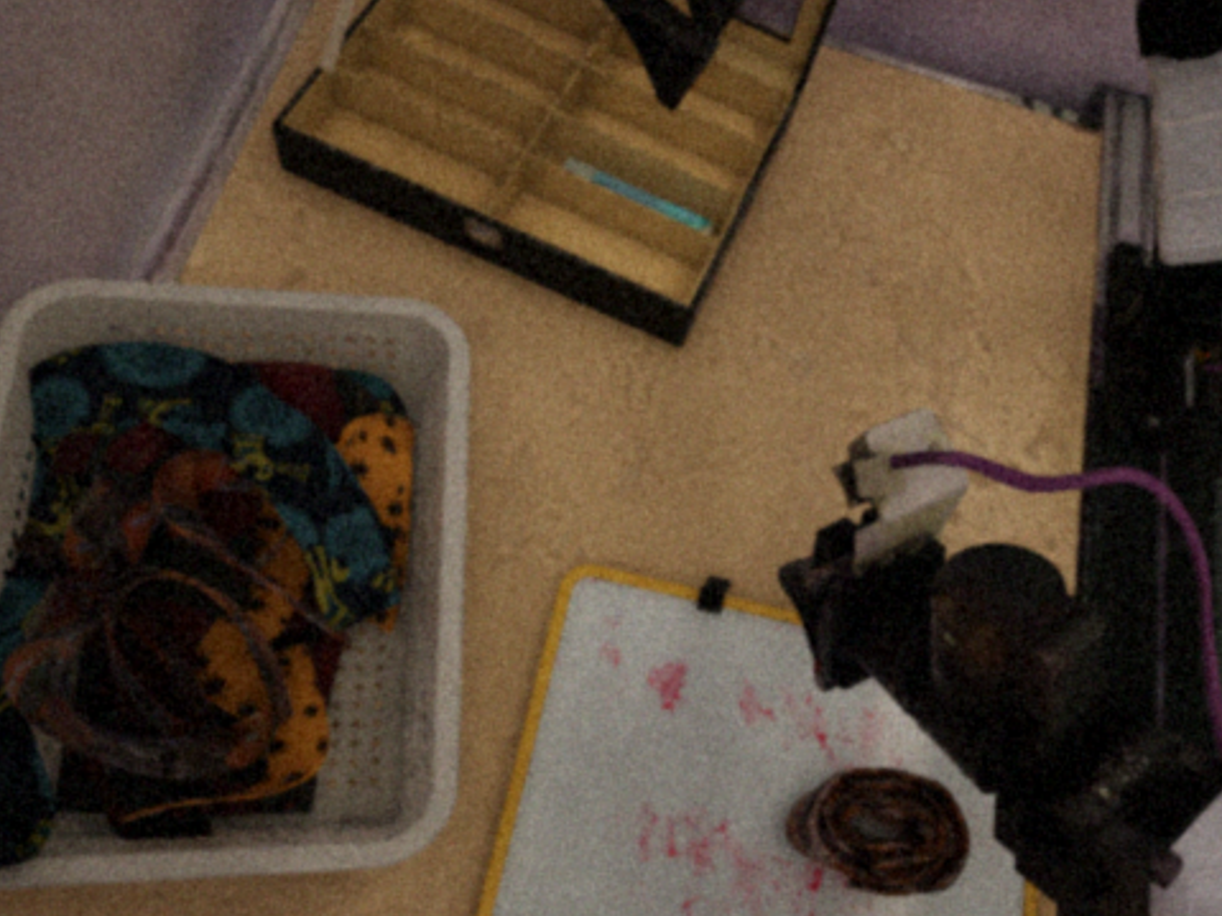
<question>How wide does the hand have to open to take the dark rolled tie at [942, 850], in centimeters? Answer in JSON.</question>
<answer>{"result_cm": 7.4}</answer>
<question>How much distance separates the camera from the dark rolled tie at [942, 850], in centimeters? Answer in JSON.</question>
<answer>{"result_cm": 64.6}</answer>
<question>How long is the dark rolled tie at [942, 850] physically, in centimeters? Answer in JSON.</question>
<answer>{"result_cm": 11.5}</answer>
